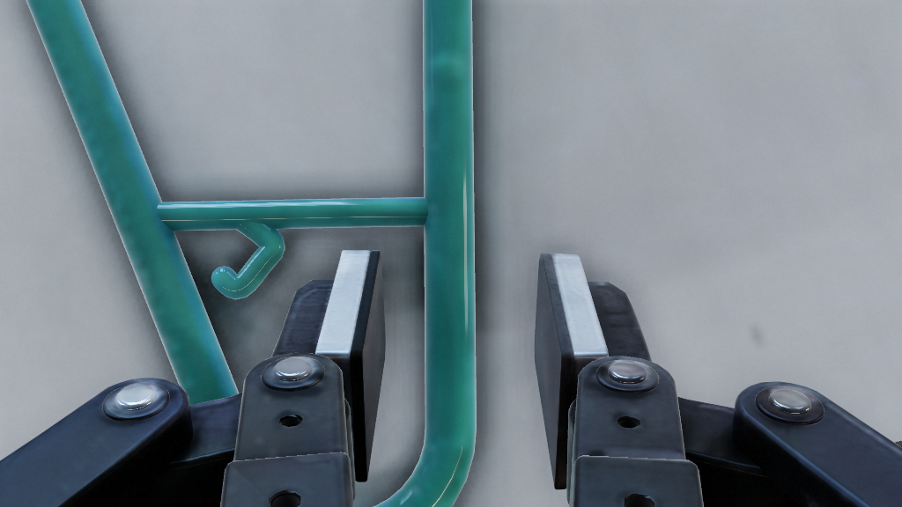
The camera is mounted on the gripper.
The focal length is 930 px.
Side of the point at (269, 4) with respect to the end effector: left or right?
Answer: left
Advance the TCP 0.06 m along its approach direction: would it remain short of the point at (276, 62)? True or false?
Answer: false
Specify the displacement of the fingertips to the point at (38, 331), resolved along the gripper's left-right, up-down and forward-back axes. (in meters)
Answer: 0.078 left, then 0.011 down, then 0.007 forward
What's the planar correction from the current tool axis to the point at (276, 62)? (in meters)
Answer: 0.034 left, then 0.034 up
How far off is the point at (269, 4) from whoever took this picture? (in meters) Just the number.
Answer: 0.179
up/down in my cam frame to face the point at (269, 4)
Answer: up
